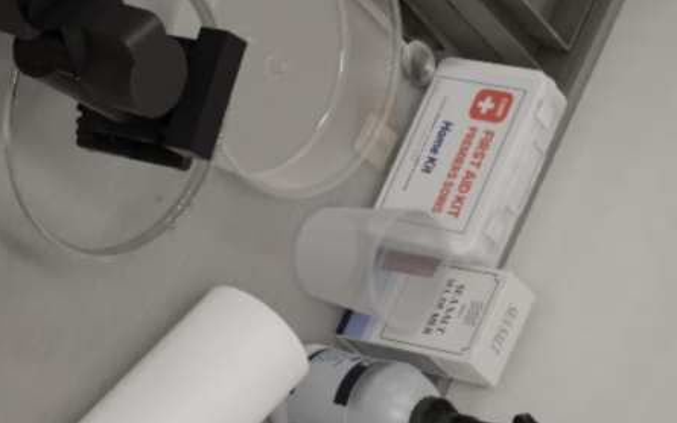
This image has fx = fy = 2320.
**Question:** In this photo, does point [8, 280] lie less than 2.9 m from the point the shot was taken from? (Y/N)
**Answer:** Y.

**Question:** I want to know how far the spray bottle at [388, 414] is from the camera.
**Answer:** 2.10 m.

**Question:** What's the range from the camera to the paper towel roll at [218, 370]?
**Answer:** 2.00 m.

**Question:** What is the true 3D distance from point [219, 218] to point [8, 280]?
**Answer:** 0.25 m.

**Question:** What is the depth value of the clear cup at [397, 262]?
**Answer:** 2.22 m.

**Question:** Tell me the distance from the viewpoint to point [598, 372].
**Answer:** 2.13 m.

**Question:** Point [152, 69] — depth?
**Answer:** 1.59 m.

